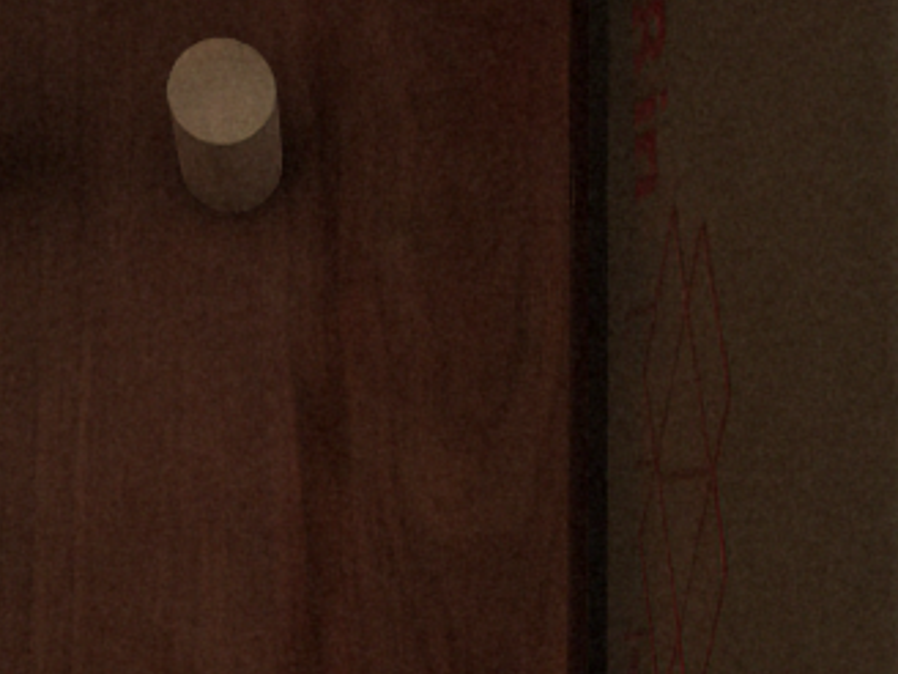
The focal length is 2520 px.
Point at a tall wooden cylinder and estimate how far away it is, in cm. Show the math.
Pixel: (217, 72)
Edge pixels: (172, 130), (278, 119)
Span in pixels = sqrt((278 - 172)**2 + (130 - 119)**2) = 107 px
Physical span ~ 3.1 cm
Depth = focal length * physical span / span in pixels = 2520 * 3.1 / 107 = 73.0 cm
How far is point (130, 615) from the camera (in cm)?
76.8
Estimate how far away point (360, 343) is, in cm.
77.8
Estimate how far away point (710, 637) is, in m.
0.73
